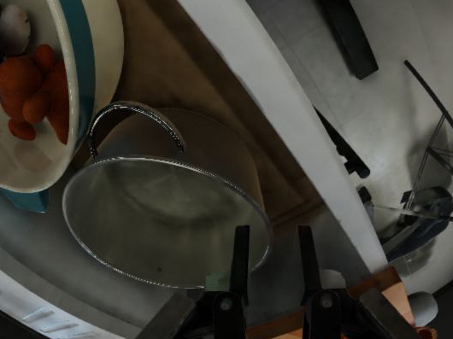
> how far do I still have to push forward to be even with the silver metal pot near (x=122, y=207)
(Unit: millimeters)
38 millimeters
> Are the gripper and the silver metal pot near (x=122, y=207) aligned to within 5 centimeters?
no
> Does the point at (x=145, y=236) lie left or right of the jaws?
left
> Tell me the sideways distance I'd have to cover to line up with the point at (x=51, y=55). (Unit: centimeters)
left 11.4 centimeters
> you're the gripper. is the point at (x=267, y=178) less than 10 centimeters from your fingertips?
yes
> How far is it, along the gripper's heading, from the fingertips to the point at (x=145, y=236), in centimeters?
2.7 centimeters
